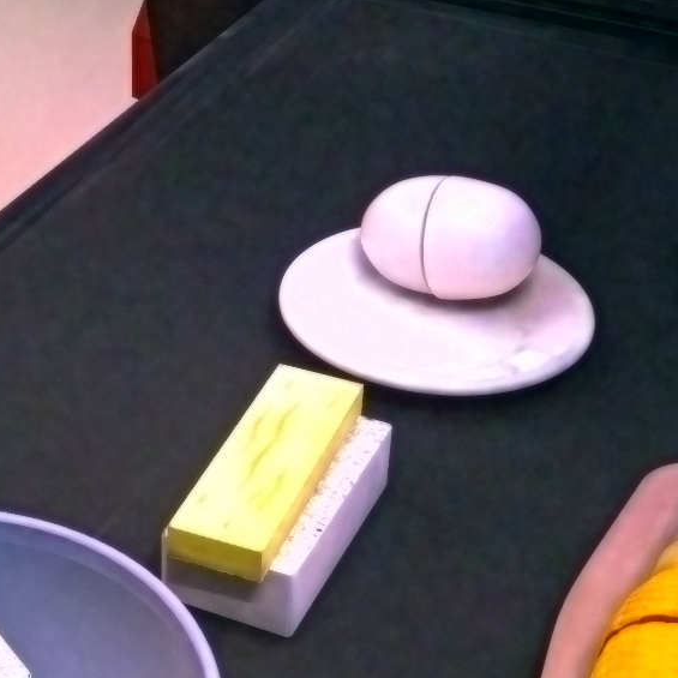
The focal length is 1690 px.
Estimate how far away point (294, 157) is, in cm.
64.5
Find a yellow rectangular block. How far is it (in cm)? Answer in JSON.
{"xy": [294, 445], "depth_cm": 43.9}
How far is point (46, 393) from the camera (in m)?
0.511
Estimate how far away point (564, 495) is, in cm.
47.8
